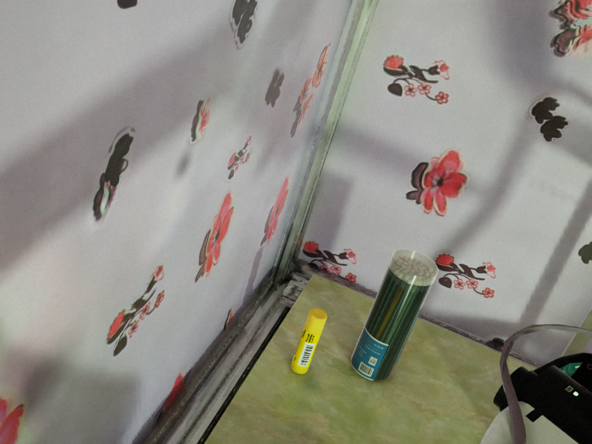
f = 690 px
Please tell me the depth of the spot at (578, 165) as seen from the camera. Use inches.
42.5
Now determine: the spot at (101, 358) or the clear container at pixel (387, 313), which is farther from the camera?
clear container at pixel (387, 313)
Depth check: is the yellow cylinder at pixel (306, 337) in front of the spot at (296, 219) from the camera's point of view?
yes
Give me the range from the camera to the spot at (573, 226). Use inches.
44.0
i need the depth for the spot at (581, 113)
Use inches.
41.3
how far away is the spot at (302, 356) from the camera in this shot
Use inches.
39.2
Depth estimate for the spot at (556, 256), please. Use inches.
45.1
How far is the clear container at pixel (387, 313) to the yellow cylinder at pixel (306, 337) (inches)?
4.7
